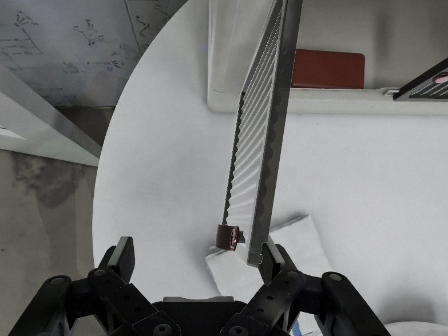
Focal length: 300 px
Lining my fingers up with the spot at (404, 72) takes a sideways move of 29.6 cm right.
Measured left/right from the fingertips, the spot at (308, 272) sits 14.4 cm right.
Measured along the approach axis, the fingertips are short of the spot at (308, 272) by 14.8 cm.
